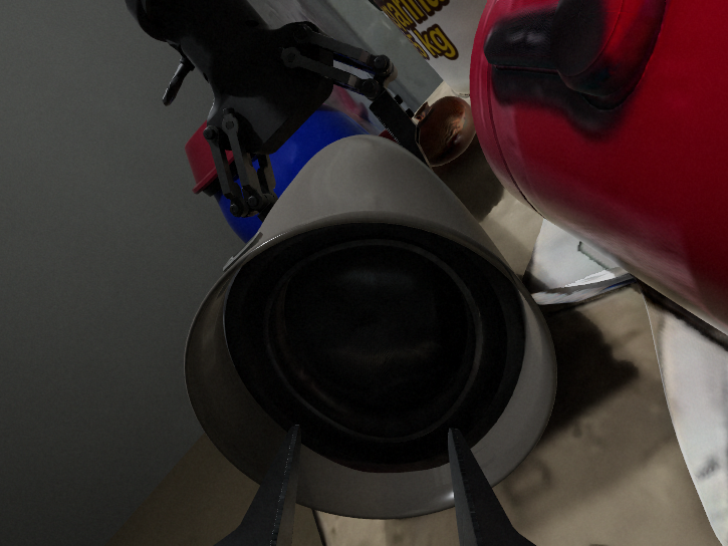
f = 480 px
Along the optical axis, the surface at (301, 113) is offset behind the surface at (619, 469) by 14.6 centimeters.
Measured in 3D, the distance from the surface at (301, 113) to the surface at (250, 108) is 3.0 centimeters.
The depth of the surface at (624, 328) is 16.3 centimeters.
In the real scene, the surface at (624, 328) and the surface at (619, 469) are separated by 4.9 centimeters, point to point.
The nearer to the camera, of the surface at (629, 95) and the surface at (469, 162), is the surface at (629, 95).
